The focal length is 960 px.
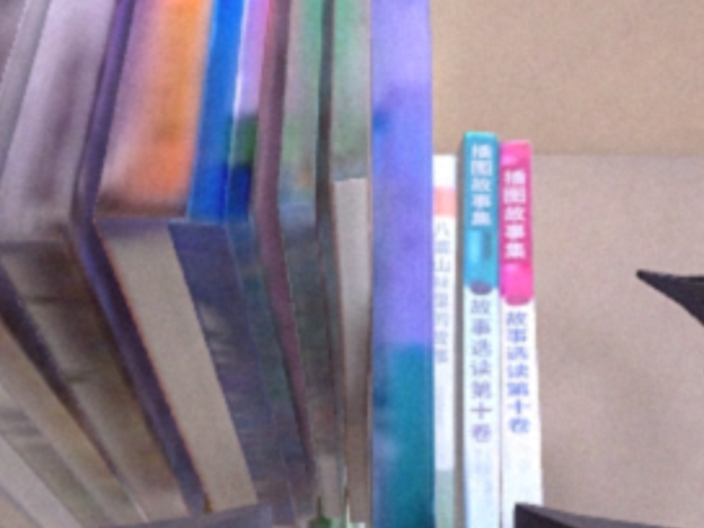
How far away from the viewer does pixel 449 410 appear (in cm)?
43.7

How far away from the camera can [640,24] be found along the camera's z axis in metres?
1.112

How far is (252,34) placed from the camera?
201 mm

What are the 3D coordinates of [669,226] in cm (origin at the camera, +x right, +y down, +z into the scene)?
(43.1, -5.2, 128.4)

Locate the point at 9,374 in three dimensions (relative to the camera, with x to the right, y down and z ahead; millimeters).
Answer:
(-73, 23, 213)

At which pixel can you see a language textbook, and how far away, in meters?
(350,102), 0.186 meters

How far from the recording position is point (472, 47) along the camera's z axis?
1.157 m

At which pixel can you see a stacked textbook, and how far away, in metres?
(141,242), 0.181 metres

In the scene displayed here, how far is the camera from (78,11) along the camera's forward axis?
19.8cm

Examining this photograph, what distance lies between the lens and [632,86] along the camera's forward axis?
121.0 cm

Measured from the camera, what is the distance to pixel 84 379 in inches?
8.58

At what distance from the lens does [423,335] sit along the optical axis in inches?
8.04
